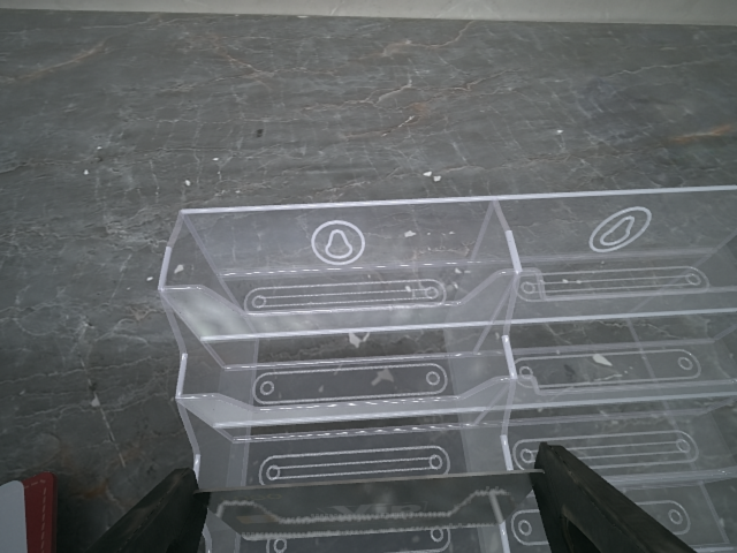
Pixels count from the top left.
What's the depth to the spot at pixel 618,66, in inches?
12.9 in
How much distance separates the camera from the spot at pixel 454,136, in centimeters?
28.2 cm
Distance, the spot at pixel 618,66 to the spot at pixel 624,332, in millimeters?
259 mm
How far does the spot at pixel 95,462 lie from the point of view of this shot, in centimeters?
17.0 cm
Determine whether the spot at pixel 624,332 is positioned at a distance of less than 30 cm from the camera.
Yes
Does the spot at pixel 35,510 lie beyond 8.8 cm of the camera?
Yes
